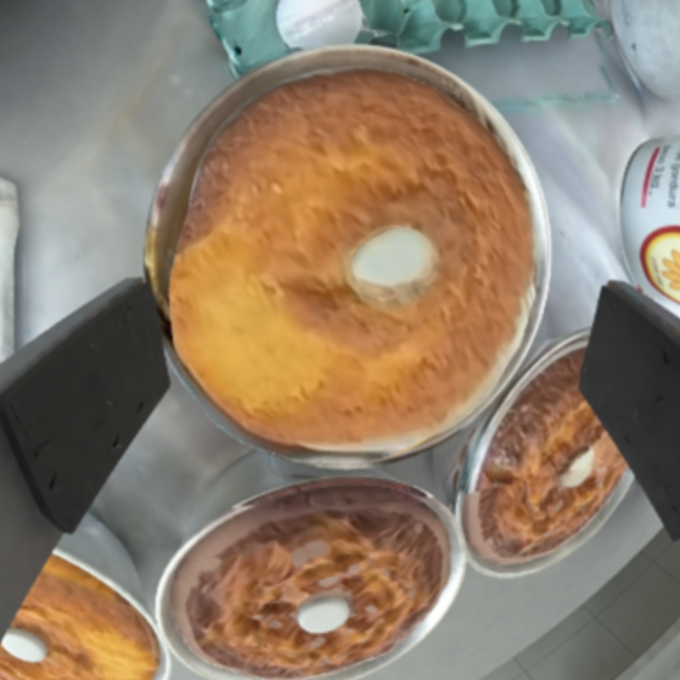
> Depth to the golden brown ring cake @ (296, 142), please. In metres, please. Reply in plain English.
The golden brown ring cake @ (296, 142) has a depth from the camera of 0.161m.
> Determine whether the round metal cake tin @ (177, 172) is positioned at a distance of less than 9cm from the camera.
no
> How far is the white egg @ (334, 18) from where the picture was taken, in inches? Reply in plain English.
Seen from the camera, the white egg @ (334, 18) lies at a depth of 6.5in.
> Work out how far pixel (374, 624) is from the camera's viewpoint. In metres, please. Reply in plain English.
Pixel (374, 624) sits 0.243m from the camera.
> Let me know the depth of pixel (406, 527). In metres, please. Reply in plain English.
From the viewpoint of this photo, pixel (406, 527) is 0.228m away.
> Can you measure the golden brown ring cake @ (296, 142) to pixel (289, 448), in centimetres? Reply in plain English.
The golden brown ring cake @ (296, 142) and pixel (289, 448) are 13.0cm apart.
